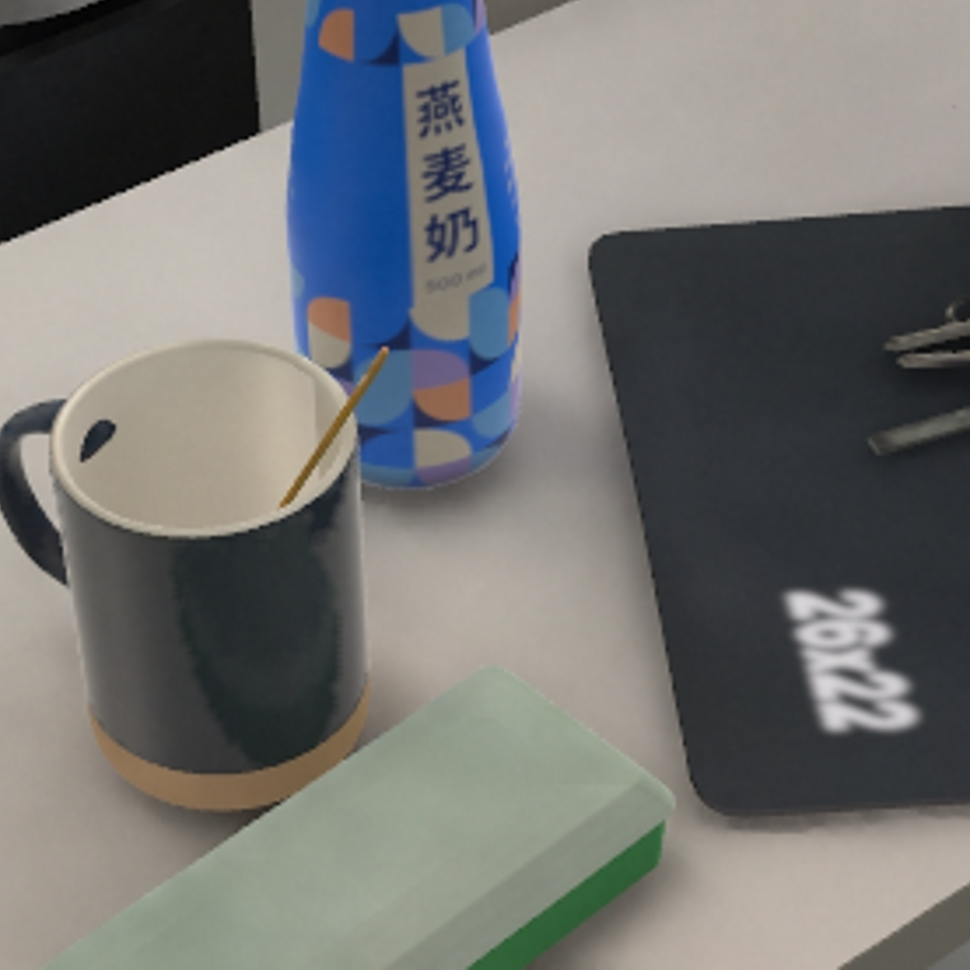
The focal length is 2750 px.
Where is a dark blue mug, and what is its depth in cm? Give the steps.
Position in the image: (274, 695)
Opposite edges: (77, 631), (360, 511)
Apparent size = sqrt((360 - 77)^2 + (631 - 511)^2) = 307 px
True size: about 8.1 cm
Depth = focal length * true size / apparent size = 2750 * 8.1 / 307 = 72.6 cm
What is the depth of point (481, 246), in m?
0.776
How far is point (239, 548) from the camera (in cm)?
67.2
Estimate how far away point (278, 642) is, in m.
0.698
